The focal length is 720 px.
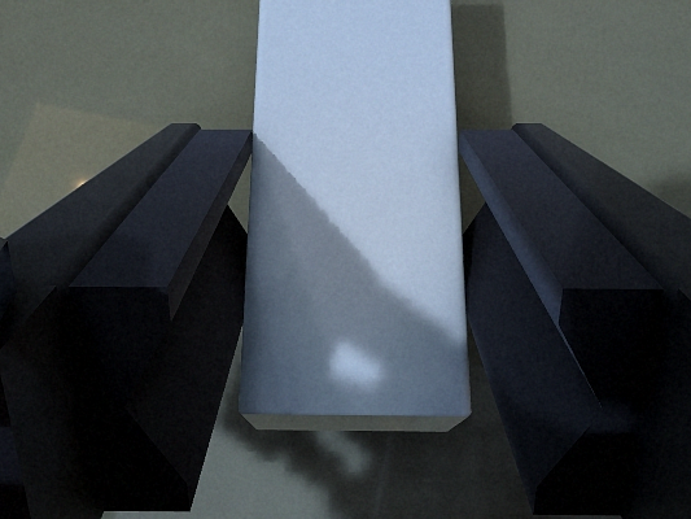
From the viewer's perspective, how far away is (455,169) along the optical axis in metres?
0.10

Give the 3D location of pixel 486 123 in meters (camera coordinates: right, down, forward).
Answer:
(0.030, -0.029, 0.154)

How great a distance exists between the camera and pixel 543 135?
3.79 inches

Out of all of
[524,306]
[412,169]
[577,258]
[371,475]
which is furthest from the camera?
[371,475]

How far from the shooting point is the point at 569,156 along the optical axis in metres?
0.09

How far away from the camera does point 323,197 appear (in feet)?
0.33

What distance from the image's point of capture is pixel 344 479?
0.13m

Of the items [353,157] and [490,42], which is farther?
[490,42]

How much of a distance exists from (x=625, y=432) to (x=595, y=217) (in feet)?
0.07

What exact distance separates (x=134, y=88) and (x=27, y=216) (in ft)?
0.12

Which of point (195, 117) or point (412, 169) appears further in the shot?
point (195, 117)

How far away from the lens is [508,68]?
6.22 inches

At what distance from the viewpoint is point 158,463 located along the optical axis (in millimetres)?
61

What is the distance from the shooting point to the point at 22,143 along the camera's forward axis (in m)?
0.15

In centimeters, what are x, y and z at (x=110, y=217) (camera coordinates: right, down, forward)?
(-2.2, -0.4, 6.6)

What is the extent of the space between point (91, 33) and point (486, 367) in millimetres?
124

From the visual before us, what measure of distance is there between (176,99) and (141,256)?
4.09 inches
